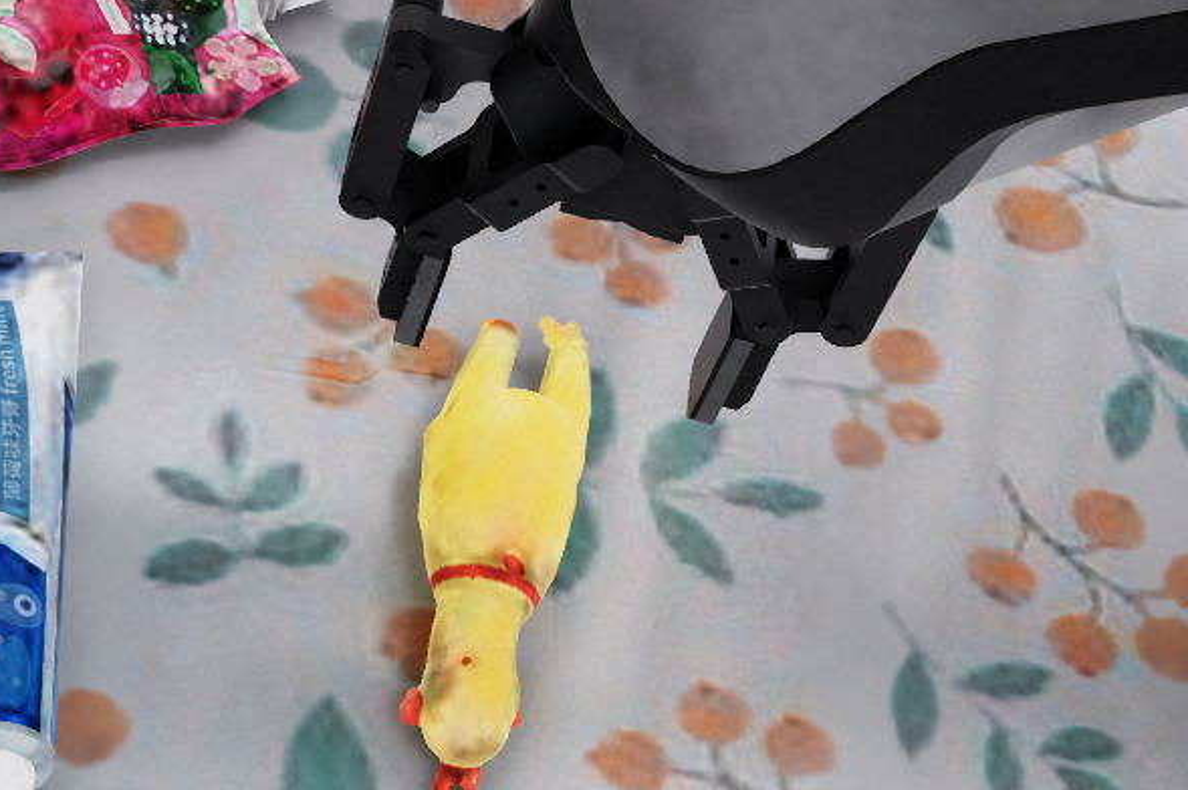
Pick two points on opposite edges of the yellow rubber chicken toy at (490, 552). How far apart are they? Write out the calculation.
Real size ≈ 3.8 cm
Edges: (423, 544), (560, 561)
Size in pixels = sqrt((560 - 423)^2 + (561 - 544)^2) = 138 px
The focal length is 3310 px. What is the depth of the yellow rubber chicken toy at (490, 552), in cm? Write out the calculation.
Depth = focal length * real size / size in pixels = 3310 * 3.8 / 138 = 91.1 cm
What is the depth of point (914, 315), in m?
1.021
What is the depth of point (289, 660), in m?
0.897
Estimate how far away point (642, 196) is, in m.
0.795
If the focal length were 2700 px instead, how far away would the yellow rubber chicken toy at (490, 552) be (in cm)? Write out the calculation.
Depth = focal length * real size / size in pixels = 2700 * 3.8 / 138 = 74.3 cm
